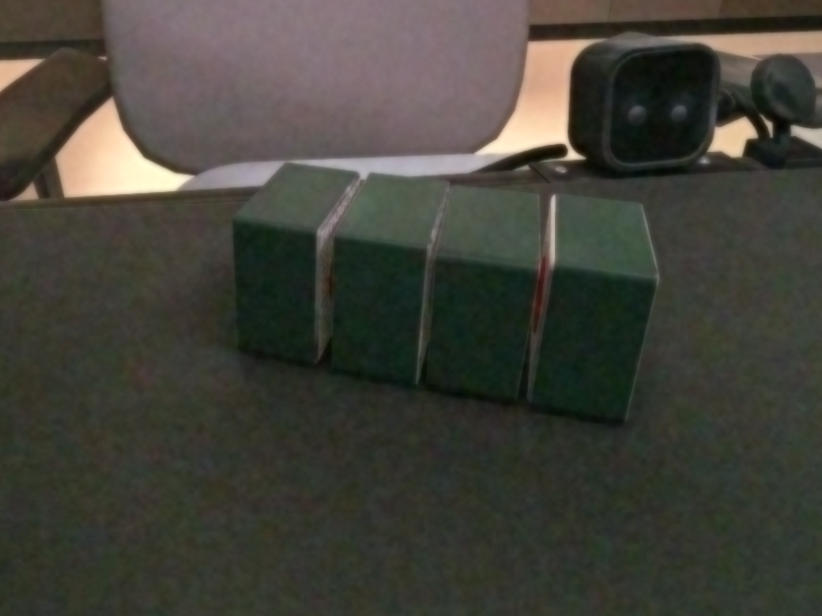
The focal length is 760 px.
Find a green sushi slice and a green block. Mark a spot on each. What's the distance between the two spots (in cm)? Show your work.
Green sushi slice: pixel (504, 240), depth ~ 16.4 cm
Green block: pixel (568, 350), depth ~ 16.1 cm
Offset in the image plane ~ 2.6 cm
Depth offset = 16.4 - 16.1 = 0.3 cm
Distance = sqrt(offset in the image plane**2 + depth offset**2) = sqrt(2.6**2 + 0.3**2) = 2.6 cm
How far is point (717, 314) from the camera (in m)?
0.21
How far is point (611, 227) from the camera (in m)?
0.17
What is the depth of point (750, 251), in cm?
23.7
